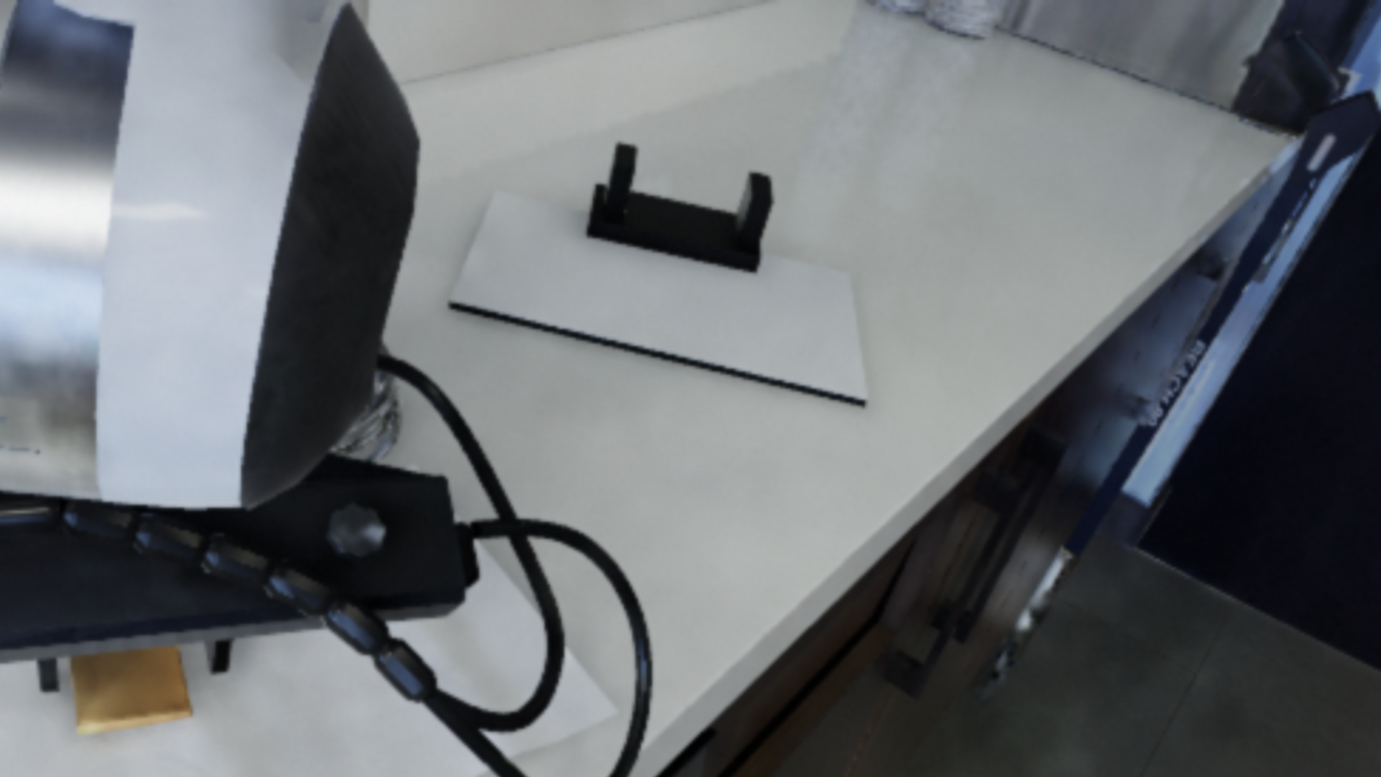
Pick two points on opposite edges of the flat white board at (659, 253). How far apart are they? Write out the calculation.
True size ~ 27.0 cm
Edge pixels: (485, 212), (853, 300)
Apparent size = sqrt((853 - 485)**2 + (300 - 212)**2) = 378 px
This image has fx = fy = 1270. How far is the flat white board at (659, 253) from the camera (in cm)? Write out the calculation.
Distance = focal length * true size / apparent size = 1270 * 27.0 / 378 = 90.7 cm
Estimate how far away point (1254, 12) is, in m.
1.475
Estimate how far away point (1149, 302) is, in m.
1.238
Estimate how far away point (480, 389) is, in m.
0.731
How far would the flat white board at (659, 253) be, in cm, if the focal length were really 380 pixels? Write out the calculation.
Distance = focal length * true size / apparent size = 380 * 27.0 / 378 = 27.1 cm
